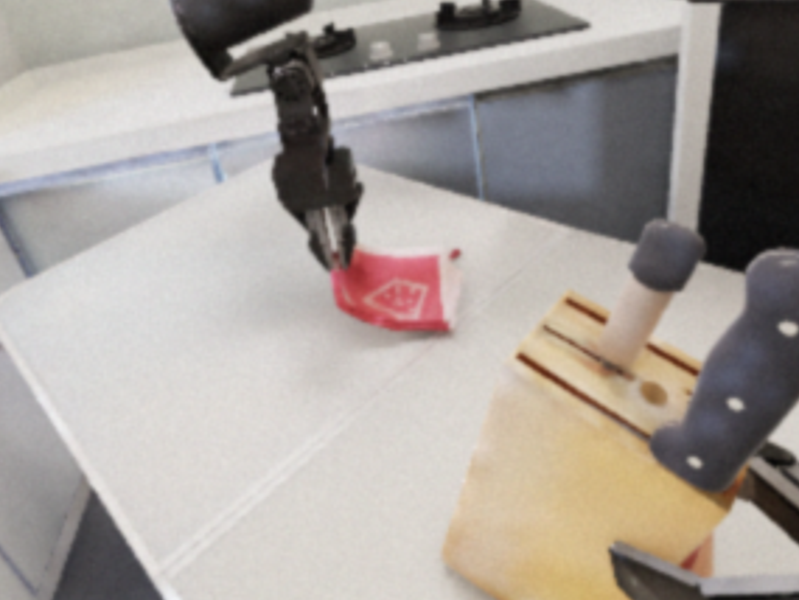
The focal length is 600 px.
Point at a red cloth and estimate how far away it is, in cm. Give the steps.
Position in the image: (396, 298)
Edge pixels: (331, 282), (459, 292)
Size in pixels = √((459 - 331)² + (292 - 282)²) = 128 px
True size ≈ 14.8 cm
Depth = focal length × true size / size in pixels = 600 × 14.8 / 128 = 69.4 cm
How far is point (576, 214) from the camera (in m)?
1.307
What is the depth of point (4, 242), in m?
1.221
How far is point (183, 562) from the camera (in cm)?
47.4
